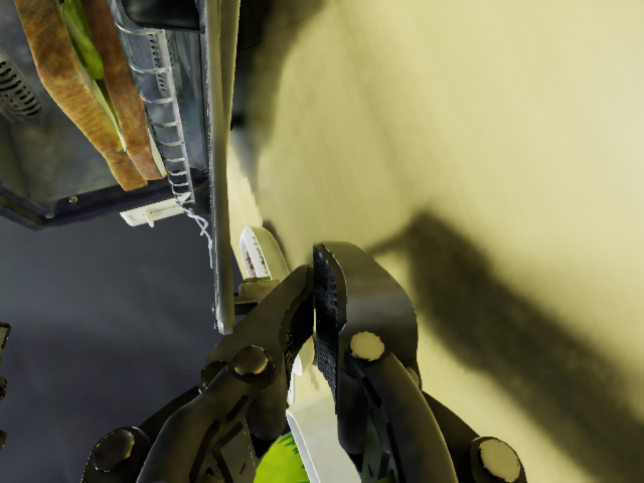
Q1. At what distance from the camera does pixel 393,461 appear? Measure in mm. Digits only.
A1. 62

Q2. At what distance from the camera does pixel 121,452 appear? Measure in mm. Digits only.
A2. 71

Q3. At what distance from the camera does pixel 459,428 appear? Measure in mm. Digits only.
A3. 82

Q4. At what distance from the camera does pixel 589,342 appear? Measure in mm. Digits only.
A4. 80

